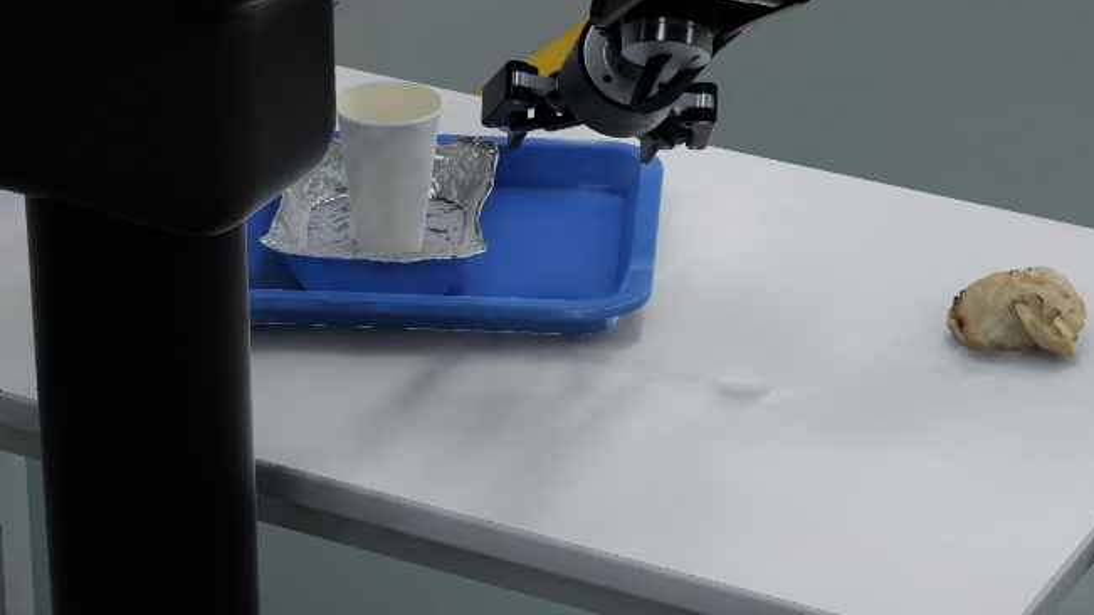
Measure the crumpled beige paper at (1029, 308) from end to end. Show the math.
Physical span ≈ 8.9 cm
Edge pixels: (953, 303), (1085, 312)
Apparent span = √((1085 - 953)² + (312 - 303)²) = 132 px
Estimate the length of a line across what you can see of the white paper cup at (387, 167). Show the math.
Physical span ≈ 6.1 cm
Edge pixels: (344, 167), (433, 167)
Apparent span = 433 - 344 = 89 px
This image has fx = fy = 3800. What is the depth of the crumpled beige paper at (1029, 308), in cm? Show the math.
Depth = focal length · physical span / apparent span = 3800 · 8.9 / 132 = 256.2 cm
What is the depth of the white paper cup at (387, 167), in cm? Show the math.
Depth = focal length · physical span / apparent span = 3800 · 6.1 / 89 = 260.4 cm
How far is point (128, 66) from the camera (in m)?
2.12
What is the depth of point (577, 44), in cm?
239.7
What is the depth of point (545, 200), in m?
2.77
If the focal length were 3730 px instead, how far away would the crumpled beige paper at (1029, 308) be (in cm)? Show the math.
Depth = focal length · physical span / apparent span = 3730 · 8.9 / 132 = 251.5 cm
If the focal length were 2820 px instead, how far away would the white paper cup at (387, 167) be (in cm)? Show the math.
Depth = focal length · physical span / apparent span = 2820 · 6.1 / 89 = 193.3 cm
